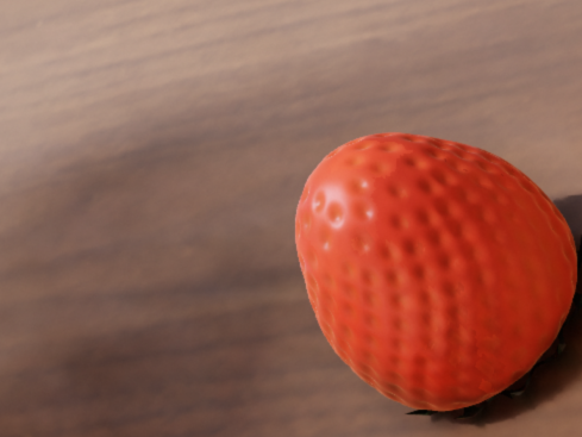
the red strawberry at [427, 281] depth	43.8 centimetres.
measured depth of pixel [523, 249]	44.2 centimetres.
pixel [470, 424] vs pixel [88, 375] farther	Pixel [88, 375].
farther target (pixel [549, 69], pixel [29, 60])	Pixel [29, 60].
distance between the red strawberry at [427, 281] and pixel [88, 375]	11.5 centimetres.
